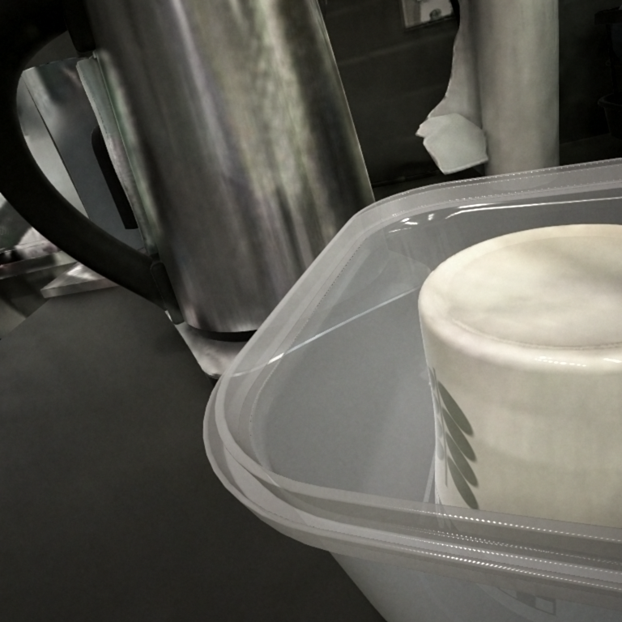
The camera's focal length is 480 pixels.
farther one between the spot at 57,462 and the black rack at 607,19	black rack at 607,19
extra camera distance the spot at 224,313 compared to the spot at 432,313 (mm)	158
the spot at 114,330 vs the spot at 223,305 nearer camera	spot at 223,305
extra depth of the spot at 150,105 over the spot at 70,553 (mm)	37
